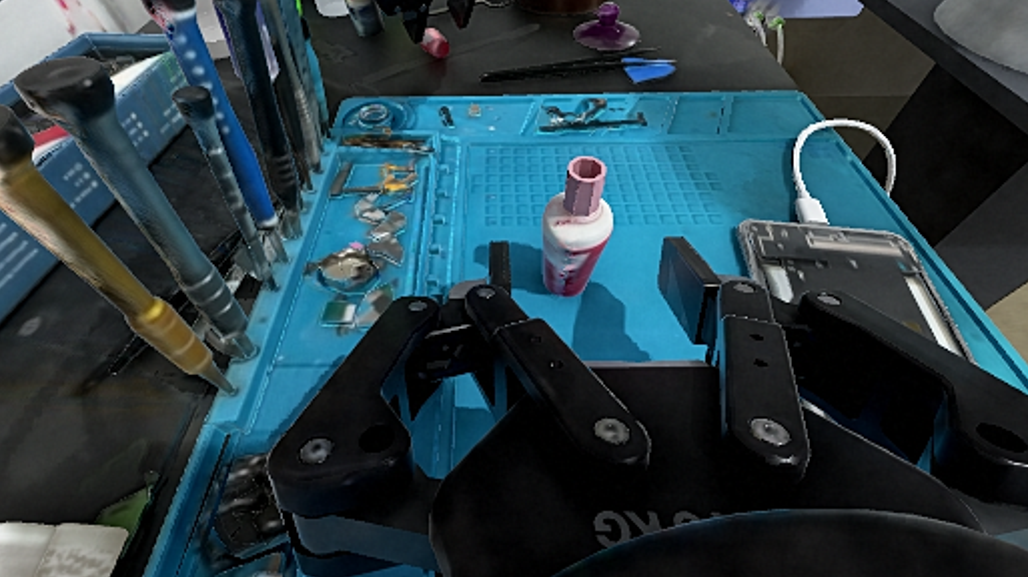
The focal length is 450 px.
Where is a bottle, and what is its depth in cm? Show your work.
Pixel: (562, 221)
Endpoints: (541, 226), (613, 226)
Size in the image = 613 - 541 = 72 px
Physical size ≈ 2.6 cm
Depth = focal length * physical size / size in the image = 450 * 2.6 / 72 = 16.2 cm
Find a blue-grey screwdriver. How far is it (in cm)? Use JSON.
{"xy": [71, 103], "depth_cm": 9.1}
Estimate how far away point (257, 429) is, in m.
0.164
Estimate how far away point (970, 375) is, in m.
0.089
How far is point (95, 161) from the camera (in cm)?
10.3
